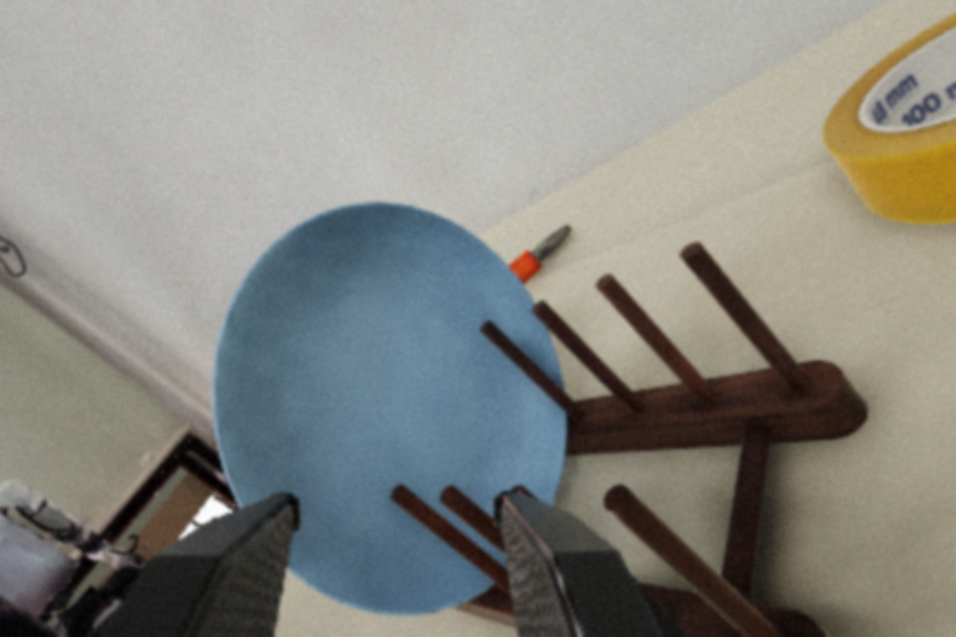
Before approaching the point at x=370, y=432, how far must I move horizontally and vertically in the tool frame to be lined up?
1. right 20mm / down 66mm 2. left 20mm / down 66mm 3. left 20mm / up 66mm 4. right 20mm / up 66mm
2
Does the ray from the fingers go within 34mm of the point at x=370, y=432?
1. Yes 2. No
2
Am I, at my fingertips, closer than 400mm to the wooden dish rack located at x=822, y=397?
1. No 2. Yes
2
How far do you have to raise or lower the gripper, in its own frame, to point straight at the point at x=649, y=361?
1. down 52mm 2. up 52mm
1
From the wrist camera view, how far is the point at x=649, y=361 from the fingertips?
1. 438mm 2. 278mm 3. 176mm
2
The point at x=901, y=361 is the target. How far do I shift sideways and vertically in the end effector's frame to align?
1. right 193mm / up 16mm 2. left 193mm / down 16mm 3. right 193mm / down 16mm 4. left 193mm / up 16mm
3
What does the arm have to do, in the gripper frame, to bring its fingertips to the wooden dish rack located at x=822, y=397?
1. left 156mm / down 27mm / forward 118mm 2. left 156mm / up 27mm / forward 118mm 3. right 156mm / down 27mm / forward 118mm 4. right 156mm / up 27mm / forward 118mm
3
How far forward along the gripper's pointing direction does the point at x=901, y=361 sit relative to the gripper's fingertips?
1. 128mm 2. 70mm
1
